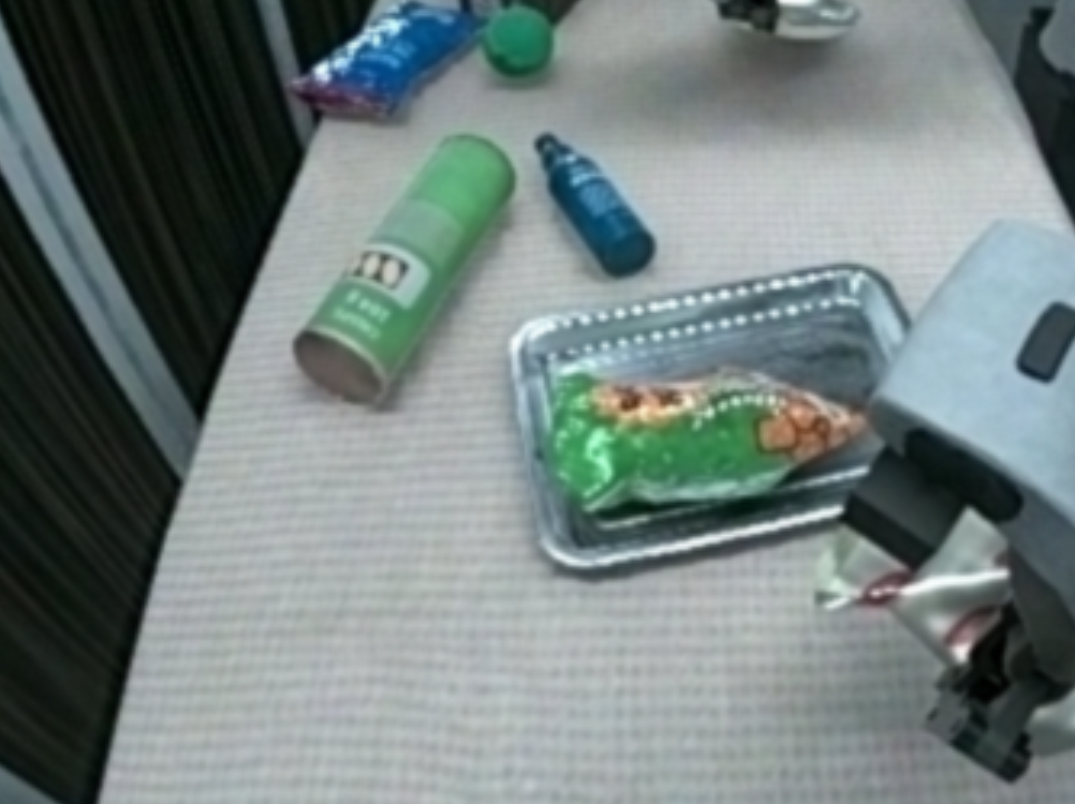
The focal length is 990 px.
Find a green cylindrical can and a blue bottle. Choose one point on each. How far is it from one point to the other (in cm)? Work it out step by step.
Green cylindrical can: pixel (458, 181), depth ≈ 68.2 cm
Blue bottle: pixel (609, 242), depth ≈ 66.8 cm
Difference in the image plane ≈ 11.7 cm
Depth difference = 68.2 − 66.8 = 1.4 cm
Total distance = √(difference in the image plane² + depth difference²) = √(11.7² + 1.4²) = 11.8 cm
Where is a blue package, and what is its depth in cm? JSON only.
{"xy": [384, 62], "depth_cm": 84.4}
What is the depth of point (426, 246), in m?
0.642
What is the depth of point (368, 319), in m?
0.592
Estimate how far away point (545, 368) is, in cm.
63.9
